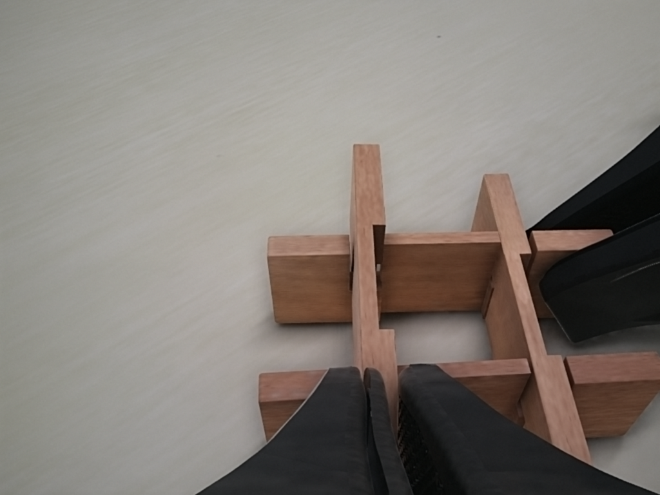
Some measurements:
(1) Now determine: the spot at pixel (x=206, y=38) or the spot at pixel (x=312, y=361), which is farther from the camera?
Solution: the spot at pixel (x=206, y=38)
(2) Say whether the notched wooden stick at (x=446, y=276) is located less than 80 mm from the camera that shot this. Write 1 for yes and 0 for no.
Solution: 0
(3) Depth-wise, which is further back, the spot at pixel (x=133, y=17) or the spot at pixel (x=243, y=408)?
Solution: the spot at pixel (x=133, y=17)
